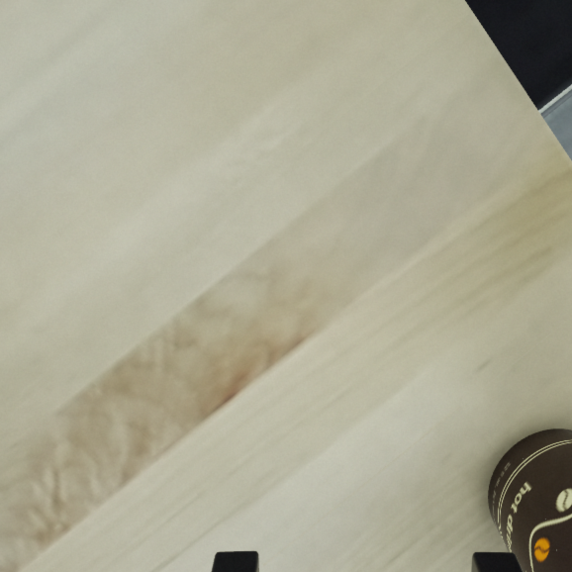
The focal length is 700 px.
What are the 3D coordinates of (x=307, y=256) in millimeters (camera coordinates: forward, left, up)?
(283, -9, 12)

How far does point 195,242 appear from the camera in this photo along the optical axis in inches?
10.91

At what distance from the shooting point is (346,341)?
29.1 cm

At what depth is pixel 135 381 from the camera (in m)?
0.286

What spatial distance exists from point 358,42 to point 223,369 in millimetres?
142

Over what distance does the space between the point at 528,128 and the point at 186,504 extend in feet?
0.697

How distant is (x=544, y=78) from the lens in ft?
3.785

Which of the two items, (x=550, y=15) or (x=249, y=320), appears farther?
(x=550, y=15)

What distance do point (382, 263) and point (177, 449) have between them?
0.377ft

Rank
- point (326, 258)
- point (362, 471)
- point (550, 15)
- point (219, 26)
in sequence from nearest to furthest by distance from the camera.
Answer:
point (219, 26) < point (326, 258) < point (362, 471) < point (550, 15)

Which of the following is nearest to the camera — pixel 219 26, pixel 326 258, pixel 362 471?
pixel 219 26

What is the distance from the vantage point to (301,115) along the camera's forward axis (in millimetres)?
271

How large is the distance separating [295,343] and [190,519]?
0.087 meters

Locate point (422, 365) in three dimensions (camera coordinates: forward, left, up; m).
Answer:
(0.297, -0.058, -0.034)

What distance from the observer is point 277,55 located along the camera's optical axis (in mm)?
266

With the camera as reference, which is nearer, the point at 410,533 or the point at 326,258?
the point at 326,258

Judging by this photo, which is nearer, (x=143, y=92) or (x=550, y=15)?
(x=143, y=92)

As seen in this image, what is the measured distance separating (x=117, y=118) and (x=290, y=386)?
12.8 centimetres

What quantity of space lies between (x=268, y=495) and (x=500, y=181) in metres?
0.165

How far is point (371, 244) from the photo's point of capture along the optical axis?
28.4cm

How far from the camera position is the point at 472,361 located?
0.299 metres

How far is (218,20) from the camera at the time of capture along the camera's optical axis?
26.1 cm

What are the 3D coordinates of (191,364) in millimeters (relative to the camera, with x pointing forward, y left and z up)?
(287, 38, -32)
